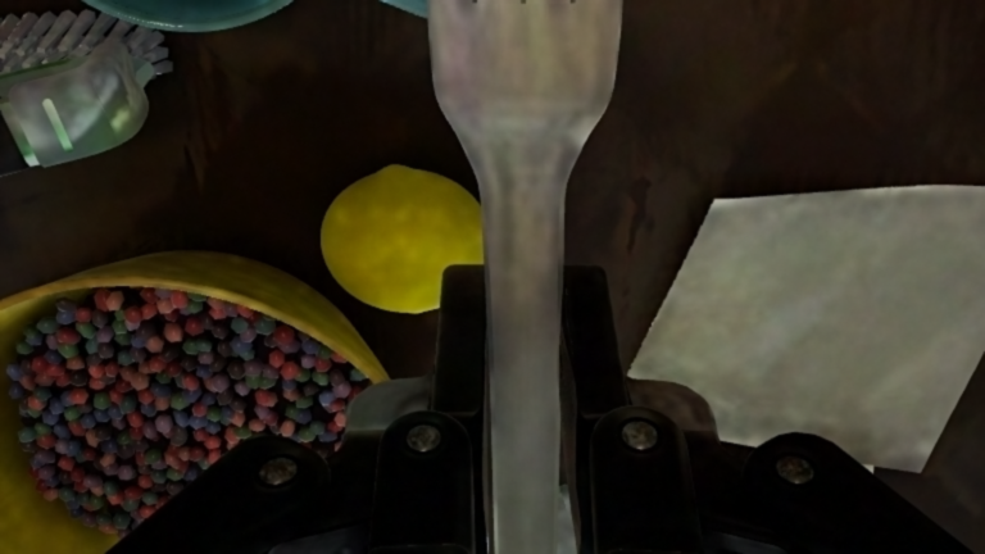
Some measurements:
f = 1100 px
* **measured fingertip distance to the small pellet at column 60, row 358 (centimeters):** 24
